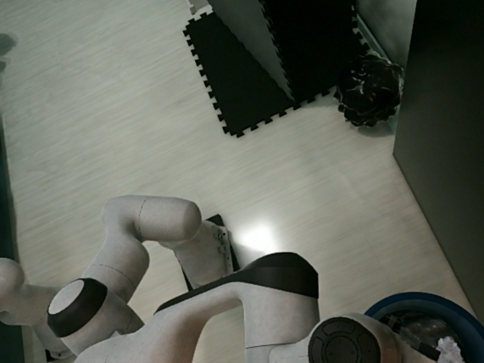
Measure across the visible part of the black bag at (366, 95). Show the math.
Actual size ≈ 22.1 cm
Edge pixels: (353, 124), (383, 58)
Size in the image = √((383 - 353)² + (124 - 58)²) = 72 px
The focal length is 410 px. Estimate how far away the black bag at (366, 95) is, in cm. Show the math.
Distance = focal length · actual size / size in the image = 410 · 22.1 / 72 = 125.8 cm
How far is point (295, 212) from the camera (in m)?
1.30
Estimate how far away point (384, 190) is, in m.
1.26
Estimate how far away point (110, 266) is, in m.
0.82
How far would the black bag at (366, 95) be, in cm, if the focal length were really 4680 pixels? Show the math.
Distance = focal length · actual size / size in the image = 4680 · 22.1 / 72 = 1436.5 cm
